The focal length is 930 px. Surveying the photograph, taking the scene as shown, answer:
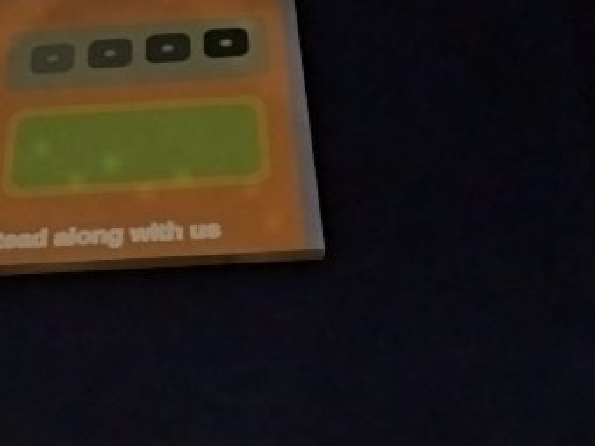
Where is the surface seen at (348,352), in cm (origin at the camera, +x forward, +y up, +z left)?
(32.8, -4.5, -1.7)

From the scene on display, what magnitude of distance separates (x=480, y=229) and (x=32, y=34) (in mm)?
207

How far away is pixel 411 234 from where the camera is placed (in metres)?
0.358

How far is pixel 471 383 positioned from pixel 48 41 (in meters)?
0.227

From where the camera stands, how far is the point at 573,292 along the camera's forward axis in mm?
346

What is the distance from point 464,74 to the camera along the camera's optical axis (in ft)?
1.332

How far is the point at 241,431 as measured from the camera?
1.011ft

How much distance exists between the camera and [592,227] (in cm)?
36.3

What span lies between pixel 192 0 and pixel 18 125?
10.0 cm

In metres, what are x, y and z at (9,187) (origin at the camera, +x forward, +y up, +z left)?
(0.353, 0.014, 0.113)

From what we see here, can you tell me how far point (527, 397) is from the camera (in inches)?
12.66

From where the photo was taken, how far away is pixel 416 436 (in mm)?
311

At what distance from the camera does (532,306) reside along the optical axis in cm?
34.2

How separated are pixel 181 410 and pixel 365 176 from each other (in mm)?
121

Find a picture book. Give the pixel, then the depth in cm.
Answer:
(107, 57), 39.5 cm
